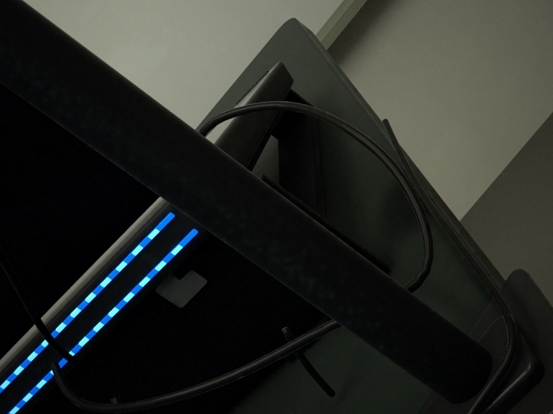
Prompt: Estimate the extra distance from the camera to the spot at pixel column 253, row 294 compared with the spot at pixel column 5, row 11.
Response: 0.249 m

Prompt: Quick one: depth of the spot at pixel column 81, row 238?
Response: 0.627 m

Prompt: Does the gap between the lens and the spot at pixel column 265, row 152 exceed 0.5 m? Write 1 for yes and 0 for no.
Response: 1

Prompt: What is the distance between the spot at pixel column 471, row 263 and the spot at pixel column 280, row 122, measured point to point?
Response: 0.364 m

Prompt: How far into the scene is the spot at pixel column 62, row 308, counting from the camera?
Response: 0.605 m

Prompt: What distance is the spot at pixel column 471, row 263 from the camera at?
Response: 0.509 m

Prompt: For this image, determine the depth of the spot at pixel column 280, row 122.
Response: 0.849 m

